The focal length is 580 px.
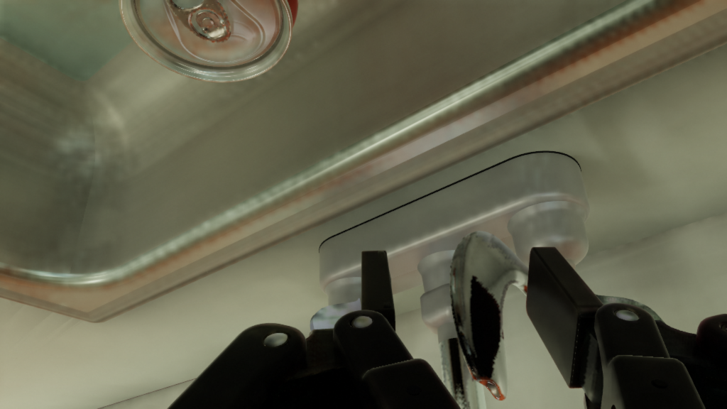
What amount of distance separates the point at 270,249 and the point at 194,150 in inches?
2.84

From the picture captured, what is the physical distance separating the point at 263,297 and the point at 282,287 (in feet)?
0.066

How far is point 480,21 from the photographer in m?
0.217

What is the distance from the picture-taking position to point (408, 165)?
0.240 m

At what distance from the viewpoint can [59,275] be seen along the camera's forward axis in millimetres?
331

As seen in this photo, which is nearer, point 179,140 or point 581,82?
point 581,82

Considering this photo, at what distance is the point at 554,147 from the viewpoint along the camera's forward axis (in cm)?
23.5

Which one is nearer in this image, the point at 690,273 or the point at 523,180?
the point at 523,180

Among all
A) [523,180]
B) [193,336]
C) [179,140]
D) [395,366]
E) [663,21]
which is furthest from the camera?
[193,336]

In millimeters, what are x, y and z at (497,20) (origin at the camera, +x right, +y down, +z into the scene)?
(49, -67, 212)

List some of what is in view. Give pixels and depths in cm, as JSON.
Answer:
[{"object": "faucet handle", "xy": [478, 256], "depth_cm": 15.5}]

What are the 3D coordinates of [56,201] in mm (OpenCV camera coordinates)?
(-185, -2, 350)

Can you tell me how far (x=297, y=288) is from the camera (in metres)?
0.346

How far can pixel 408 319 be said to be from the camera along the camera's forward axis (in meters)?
0.380

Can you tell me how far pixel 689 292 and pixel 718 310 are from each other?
0.049ft

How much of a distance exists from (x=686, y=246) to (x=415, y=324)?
6.44 inches

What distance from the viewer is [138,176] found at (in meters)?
0.354

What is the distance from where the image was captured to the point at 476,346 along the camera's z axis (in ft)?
0.422
